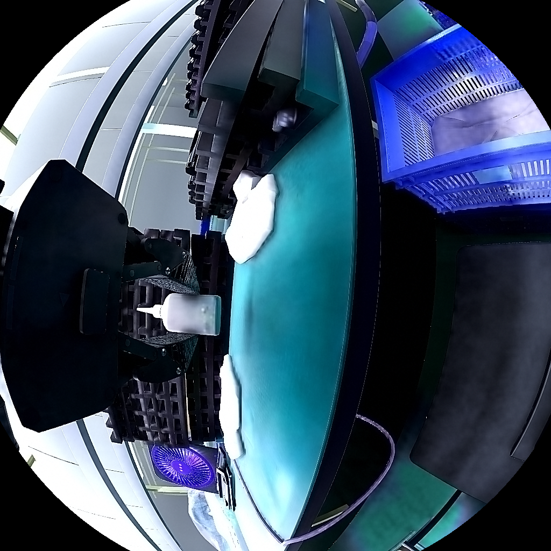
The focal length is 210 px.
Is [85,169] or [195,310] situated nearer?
[195,310]

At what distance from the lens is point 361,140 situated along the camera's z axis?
0.298 ft

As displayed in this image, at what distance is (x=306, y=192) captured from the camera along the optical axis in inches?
4.35

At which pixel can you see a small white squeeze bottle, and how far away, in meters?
(179, 310), 0.175 meters

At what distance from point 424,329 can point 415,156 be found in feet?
2.035

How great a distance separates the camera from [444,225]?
2.000ft

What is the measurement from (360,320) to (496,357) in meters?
0.453

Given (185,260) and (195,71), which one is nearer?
(185,260)

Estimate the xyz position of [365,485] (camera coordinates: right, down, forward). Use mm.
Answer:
(482, 1131, 683)

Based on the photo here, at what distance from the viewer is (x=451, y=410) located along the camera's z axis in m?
0.303

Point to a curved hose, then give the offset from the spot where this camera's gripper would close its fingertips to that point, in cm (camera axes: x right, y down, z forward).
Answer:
(363, 53), offset (16.6, -26.2, -7.3)

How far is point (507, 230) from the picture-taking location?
1.177 feet

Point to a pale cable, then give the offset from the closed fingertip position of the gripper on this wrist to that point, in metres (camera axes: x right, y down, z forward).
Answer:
[355, 503], offset (0.142, 0.148, -0.099)

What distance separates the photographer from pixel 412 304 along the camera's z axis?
73.7 cm

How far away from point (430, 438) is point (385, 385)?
0.492 meters

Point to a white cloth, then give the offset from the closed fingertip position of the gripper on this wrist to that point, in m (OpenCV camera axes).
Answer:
[242, 234], offset (0.047, -0.073, -0.004)

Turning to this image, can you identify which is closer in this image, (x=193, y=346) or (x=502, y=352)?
(x=193, y=346)

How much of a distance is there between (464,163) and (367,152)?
11.37 inches

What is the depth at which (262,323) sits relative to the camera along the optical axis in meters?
0.159

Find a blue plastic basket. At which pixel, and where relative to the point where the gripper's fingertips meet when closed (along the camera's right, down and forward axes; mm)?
(471, 148), offset (343, -209, -26)

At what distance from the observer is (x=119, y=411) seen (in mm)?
238

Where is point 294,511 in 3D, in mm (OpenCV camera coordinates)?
(12, 154, 78)
